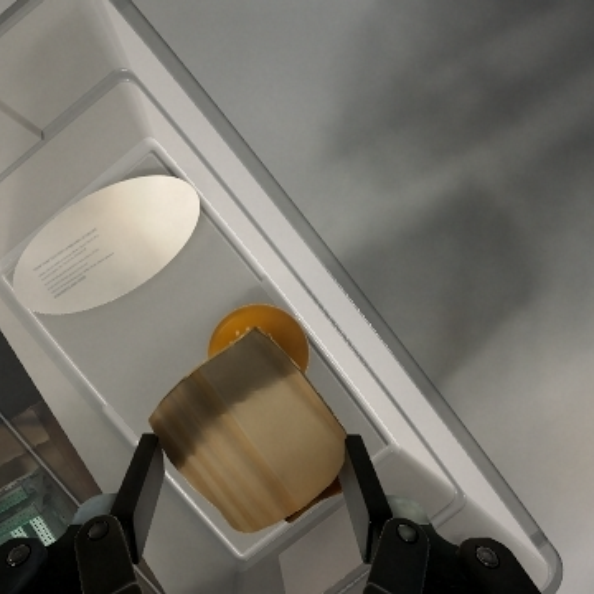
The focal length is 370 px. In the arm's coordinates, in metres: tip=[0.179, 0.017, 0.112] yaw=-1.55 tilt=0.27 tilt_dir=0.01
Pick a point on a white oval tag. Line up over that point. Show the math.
White oval tag: at (137, 212)
Going straight down, the gripper lands at: (250, 375)
Gap right in the image ≈ -0.078 m
Gap up in the image ≈ 0.111 m
Image right, in the arm's axes = (cos(yaw), sin(yaw)) = (cos(-1.55), sin(-1.55)) = (0.021, -1.000)
Image up, in the arm's axes = (-sin(yaw), cos(yaw)) = (1.000, 0.021)
Move = gap right × image right + gap up × image up = -0.078 × (0.021, -1.000) + 0.111 × (1.000, 0.021) = (0.109, 0.080) m
Goal = tip + move = (0.179, 0.017) + (0.109, 0.080) = (0.288, 0.097) m
Distance to move = √(0.109² + 0.080²) = 0.135 m
Already lined up (within 0.02 m)? 0.135 ≥ 0.02, so no
